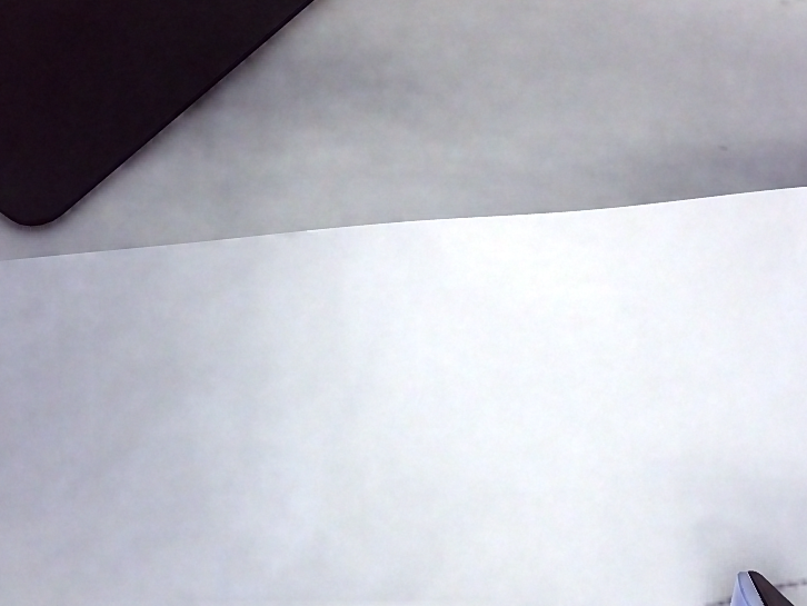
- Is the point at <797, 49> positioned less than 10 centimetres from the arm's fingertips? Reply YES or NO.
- NO
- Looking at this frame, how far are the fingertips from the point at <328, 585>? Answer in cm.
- 0.8 centimetres
